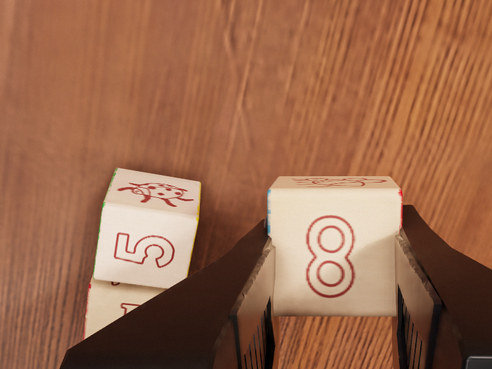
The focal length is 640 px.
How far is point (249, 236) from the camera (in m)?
0.14
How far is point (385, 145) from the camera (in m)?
0.24
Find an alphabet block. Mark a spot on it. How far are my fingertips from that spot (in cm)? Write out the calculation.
Where the fingertips would meet: at (334, 233), depth: about 16.5 cm
Alphabet block: at (317, 224), depth: about 14.4 cm
Forward = object depth - fingertip depth = 14.4 - 16.5 = -2.1 cm
Right of the fingertips: about -0.4 cm
Down from the fingertips: about -0.4 cm
Distance = sqrt(forward^2 + right^2 + down^2) = sqrt((-2.1)^2 + (-0.4)^2 + (-0.4)^2) = 2.2 cm
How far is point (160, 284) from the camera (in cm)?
21.7
